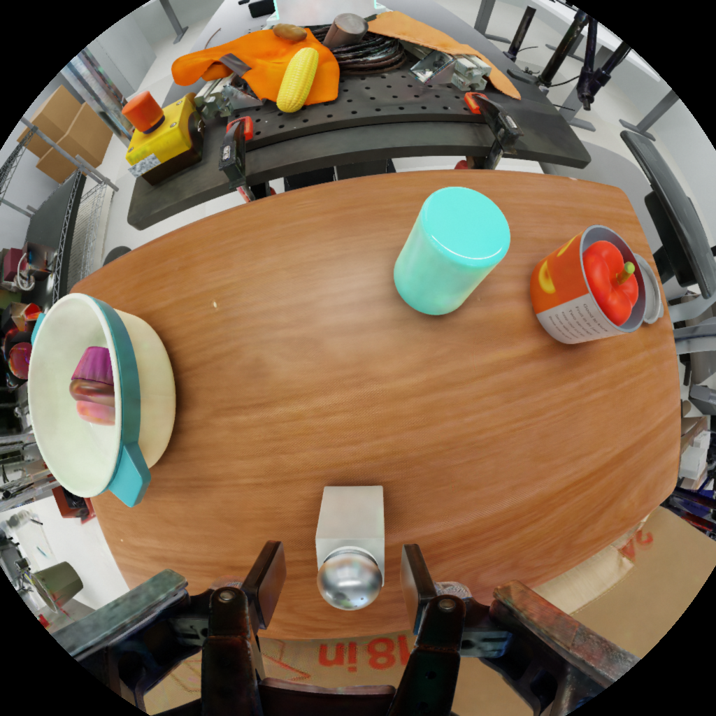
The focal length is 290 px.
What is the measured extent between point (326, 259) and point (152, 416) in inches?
5.55

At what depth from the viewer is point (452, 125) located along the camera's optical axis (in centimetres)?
22.8

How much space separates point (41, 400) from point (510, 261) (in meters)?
0.355

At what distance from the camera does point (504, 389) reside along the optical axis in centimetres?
16.0

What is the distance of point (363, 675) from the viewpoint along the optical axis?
0.403ft

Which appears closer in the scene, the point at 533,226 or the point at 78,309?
the point at 78,309

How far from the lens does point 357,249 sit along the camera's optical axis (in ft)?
0.552

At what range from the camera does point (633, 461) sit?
0.500 ft

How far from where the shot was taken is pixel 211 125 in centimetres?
23.8

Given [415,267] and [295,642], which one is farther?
[295,642]

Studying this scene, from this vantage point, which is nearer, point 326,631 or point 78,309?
point 78,309

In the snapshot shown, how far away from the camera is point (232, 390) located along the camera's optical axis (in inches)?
6.41

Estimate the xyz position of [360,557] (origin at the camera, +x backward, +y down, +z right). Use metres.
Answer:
(-0.090, 0.076, 0.001)

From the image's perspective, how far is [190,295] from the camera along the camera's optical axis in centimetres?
16.8

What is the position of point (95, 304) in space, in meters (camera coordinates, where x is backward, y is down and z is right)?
(-0.107, -0.029, -0.143)

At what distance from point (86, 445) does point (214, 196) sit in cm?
26.6

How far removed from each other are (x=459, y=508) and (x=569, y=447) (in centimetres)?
9.2
